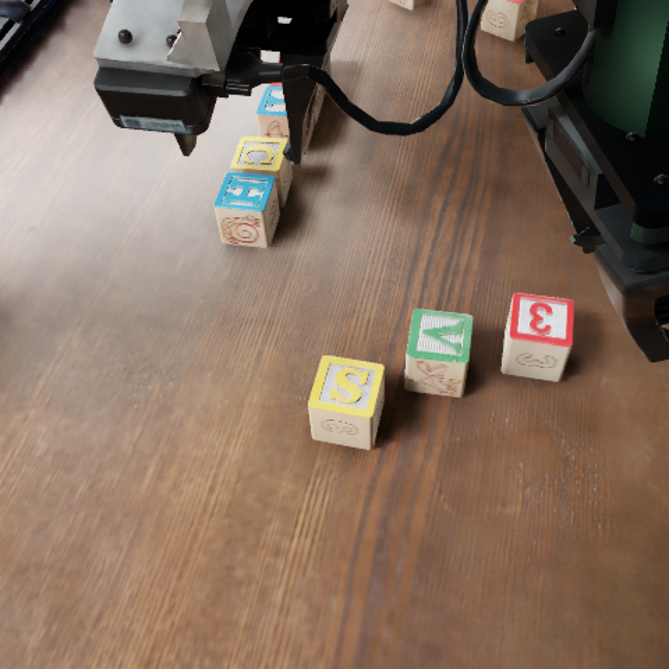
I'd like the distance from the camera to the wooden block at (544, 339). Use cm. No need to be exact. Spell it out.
thirty-seven centimetres

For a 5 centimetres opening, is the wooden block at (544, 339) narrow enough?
yes

